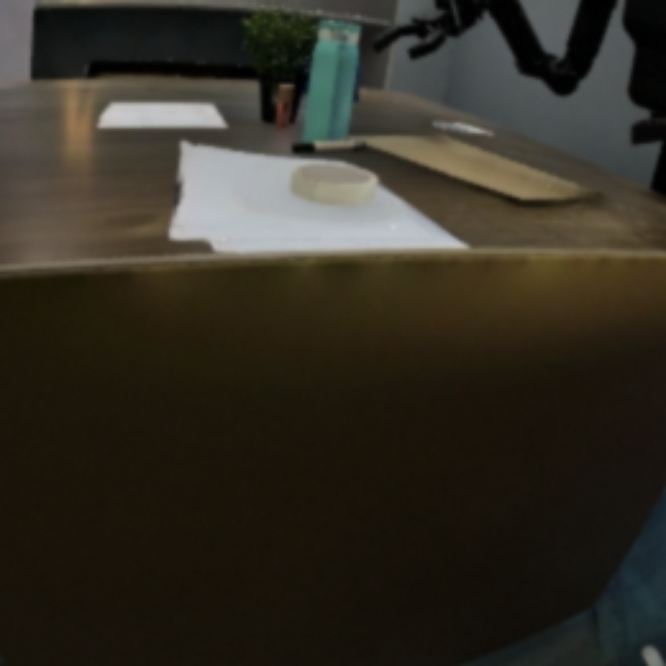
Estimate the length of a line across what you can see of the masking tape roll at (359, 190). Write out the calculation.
Real size ≈ 8.9 cm
Edge pixels: (292, 179), (376, 189)
Size in pixels = √((376 − 292)² + (189 − 179)²) = 85 px
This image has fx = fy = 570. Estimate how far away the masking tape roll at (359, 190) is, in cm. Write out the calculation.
Depth = focal length × real size / size in pixels = 570 × 8.9 / 85 = 59.7 cm
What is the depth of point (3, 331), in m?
0.317
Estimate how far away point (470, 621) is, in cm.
77.3
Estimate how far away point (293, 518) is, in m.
0.505
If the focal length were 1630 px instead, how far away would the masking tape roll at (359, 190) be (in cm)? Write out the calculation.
Depth = focal length × real size / size in pixels = 1630 × 8.9 / 85 = 170.7 cm
